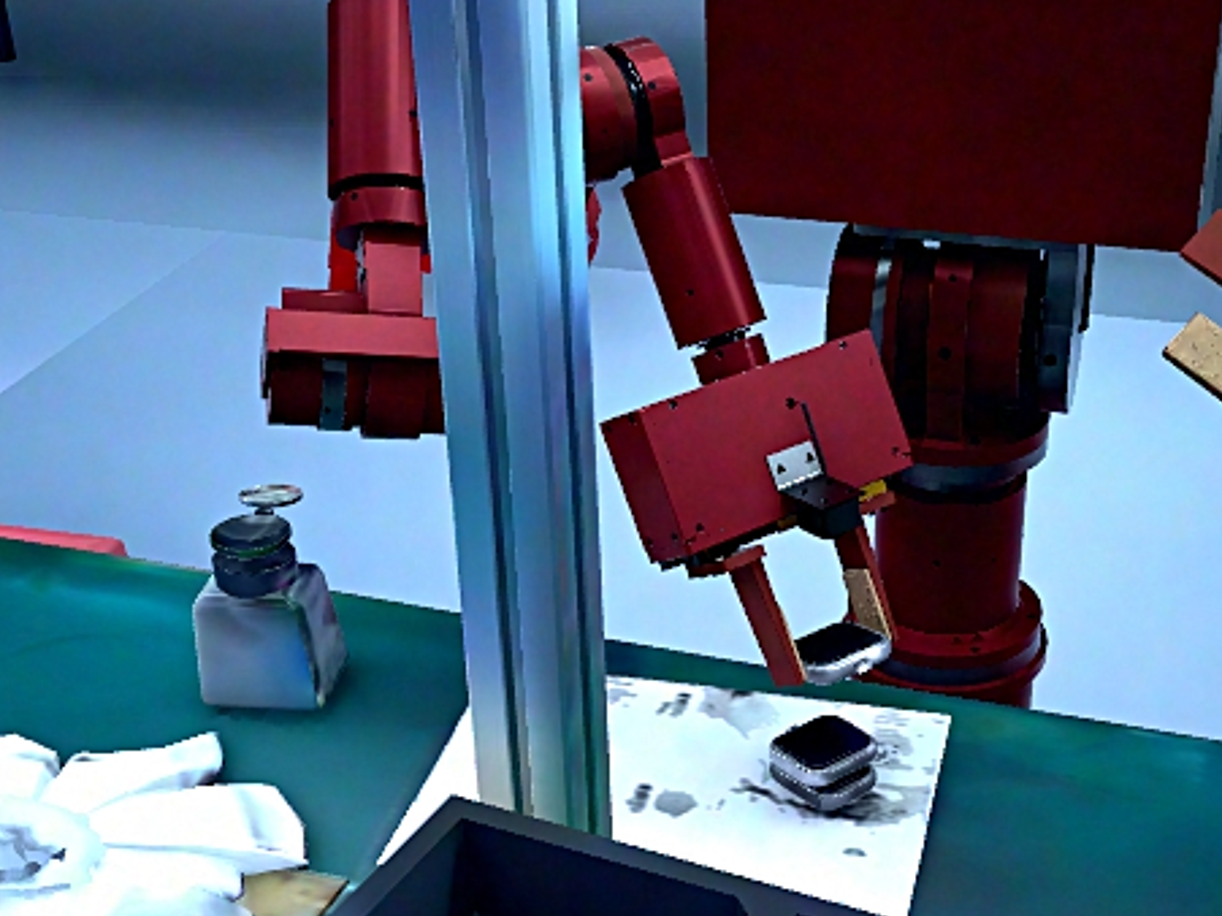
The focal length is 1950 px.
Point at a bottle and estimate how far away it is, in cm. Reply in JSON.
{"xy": [258, 646], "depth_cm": 108.2}
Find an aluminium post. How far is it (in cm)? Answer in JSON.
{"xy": [535, 294], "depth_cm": 67.3}
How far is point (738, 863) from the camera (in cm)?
99.1
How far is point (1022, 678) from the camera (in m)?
1.320
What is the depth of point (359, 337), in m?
1.118
